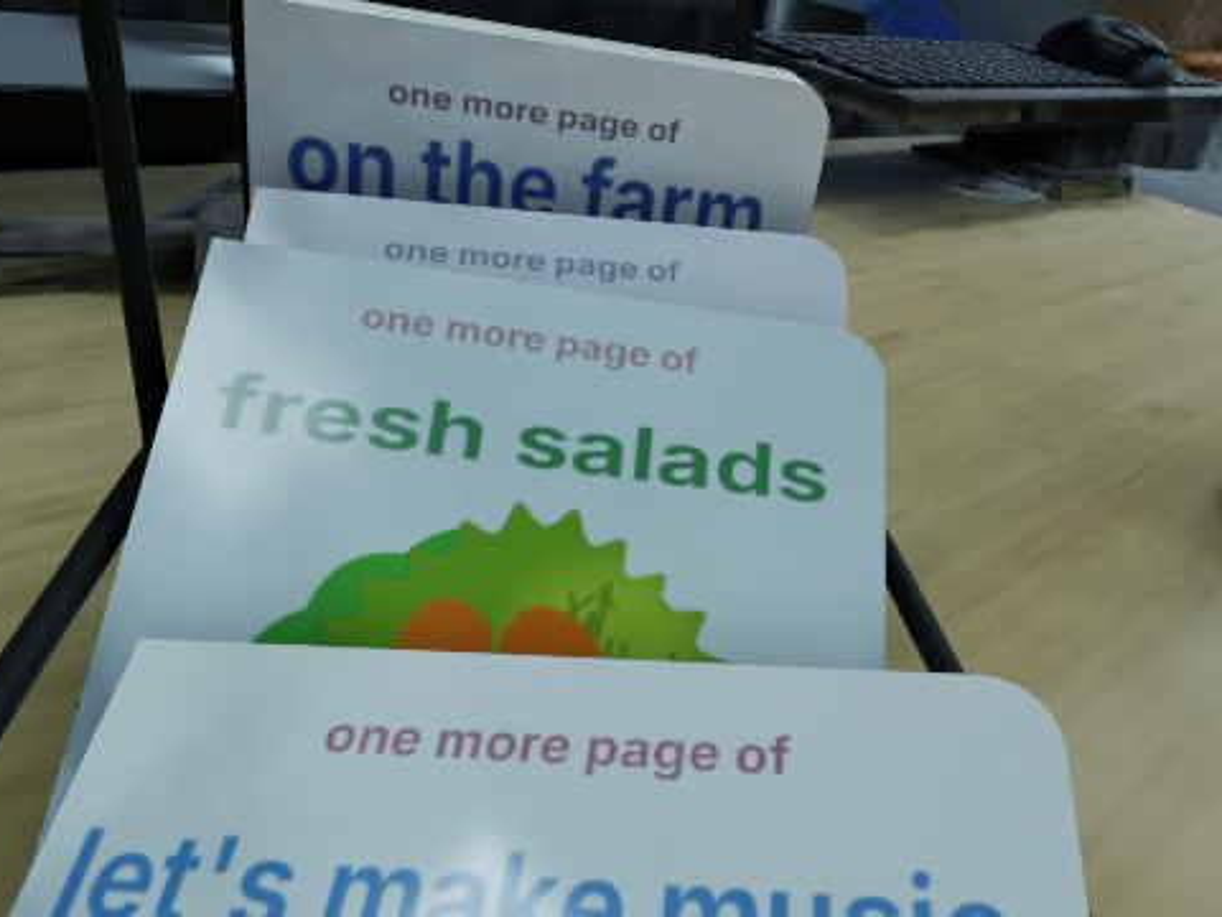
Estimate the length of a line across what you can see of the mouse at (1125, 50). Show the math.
Physical span: about 8.6 cm
Edges: (1044, 30), (1175, 63)
Apparent span = sqrt((1175 - 1044)^2 + (63 - 30)^2) = 135 px
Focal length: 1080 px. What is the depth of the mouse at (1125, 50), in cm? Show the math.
Distance from the camera = focal length * physical span / apparent span = 1080 * 8.6 / 135 = 68.8 cm
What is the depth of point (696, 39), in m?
0.457
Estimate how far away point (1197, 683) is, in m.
0.224
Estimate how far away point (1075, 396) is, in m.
0.364
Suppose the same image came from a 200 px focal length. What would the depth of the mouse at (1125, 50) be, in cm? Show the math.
Distance from the camera = focal length * physical span / apparent span = 200 * 8.6 / 135 = 12.7 cm
